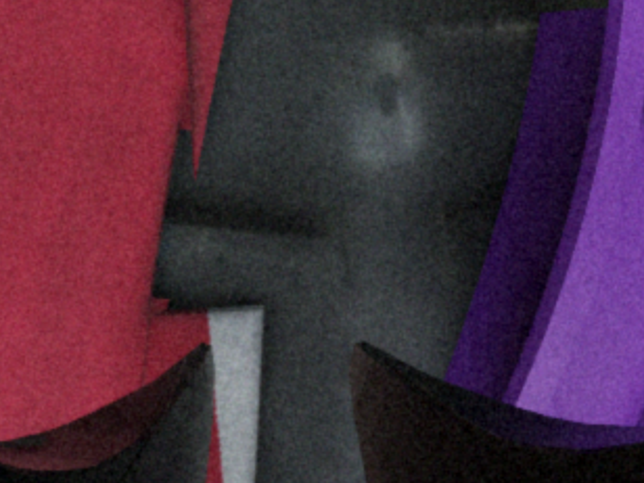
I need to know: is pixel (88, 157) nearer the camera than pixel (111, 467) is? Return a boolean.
False

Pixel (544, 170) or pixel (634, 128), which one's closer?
Pixel (634, 128)

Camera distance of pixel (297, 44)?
16.7 cm

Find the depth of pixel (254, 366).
19.0 cm

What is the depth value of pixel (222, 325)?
18.0 cm

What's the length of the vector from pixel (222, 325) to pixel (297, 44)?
10.8 cm

